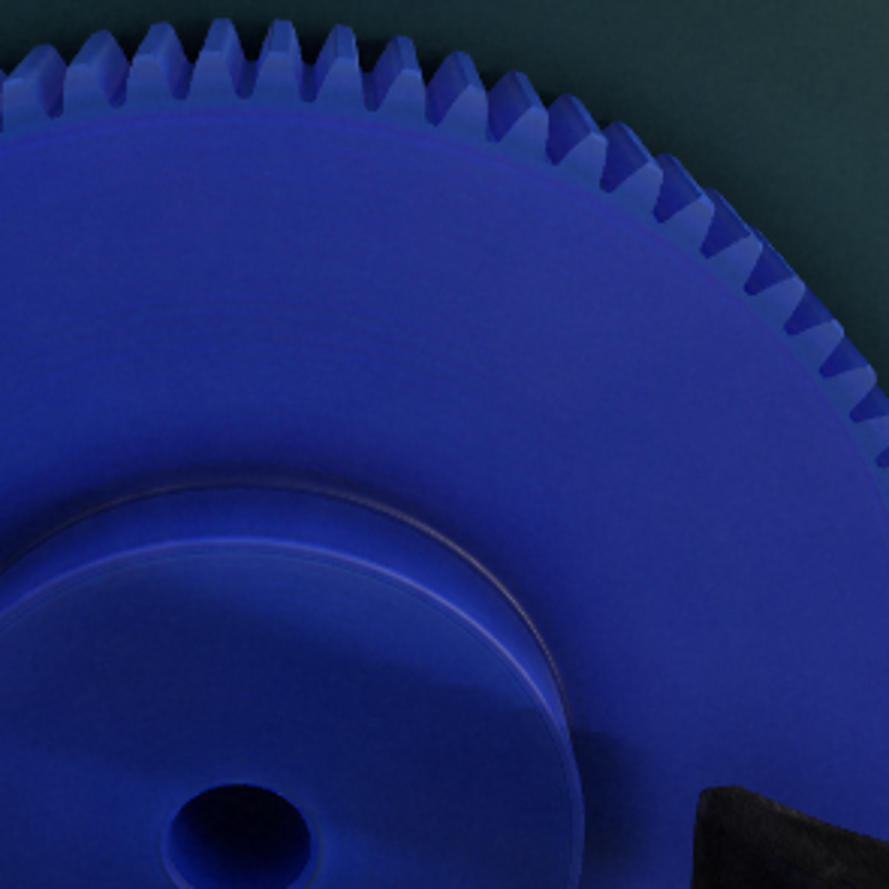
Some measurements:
> left or right of the gripper, pixel (727, 655)?
Right, as far as I can tell.
> Pixel (727, 655): how far in front of the fingers, along the direction the hand points?
Close to 1.2 centimetres.
> In the camera on the hand, pixel (727, 655) is how much up or down from the gripper center line?
1.0 centimetres up.
